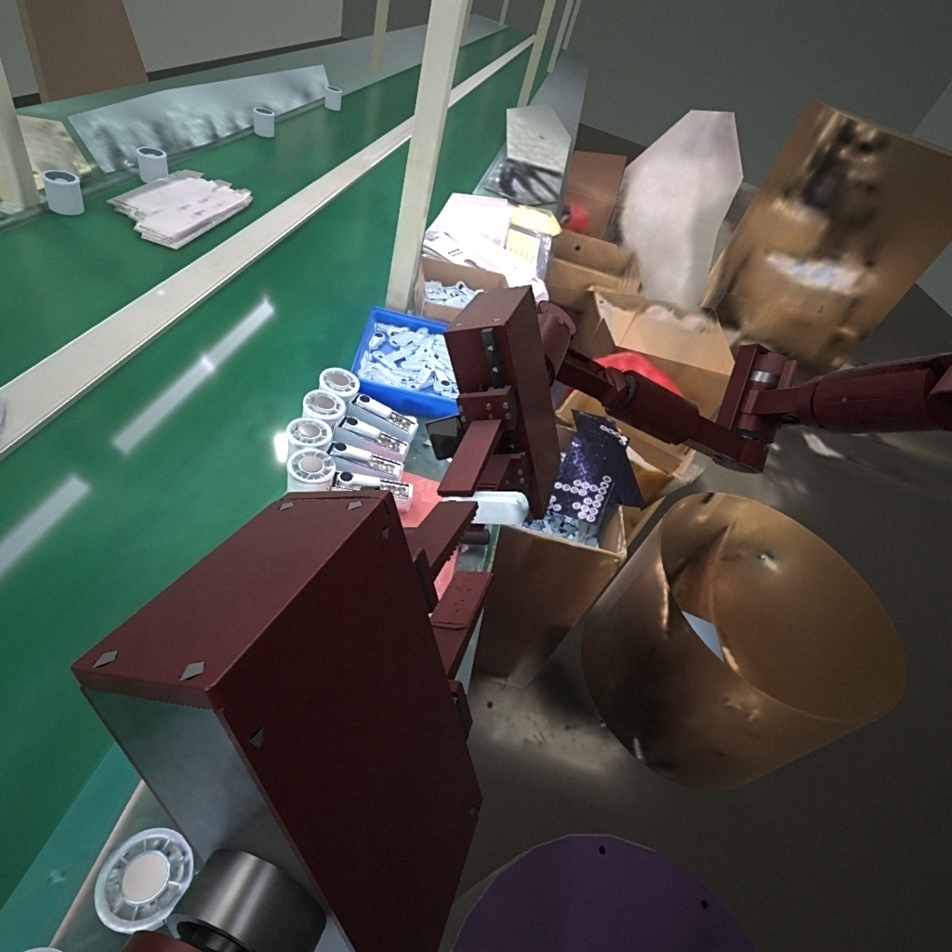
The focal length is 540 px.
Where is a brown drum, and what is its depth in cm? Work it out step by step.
Pixel: (808, 649)
Endpoints: (655, 771), (829, 545)
Apparent span = √((829 − 655)² + (771 − 545)²) = 285 px
True span ≈ 72.2 cm
Distance = focal length × true span / apparent span = 540 × 72.2 / 285 = 136.8 cm
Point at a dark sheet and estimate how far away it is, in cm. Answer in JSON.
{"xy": [583, 462], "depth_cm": 114.0}
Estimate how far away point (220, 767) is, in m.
0.121
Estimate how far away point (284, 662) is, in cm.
12.6
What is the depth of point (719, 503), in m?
1.435
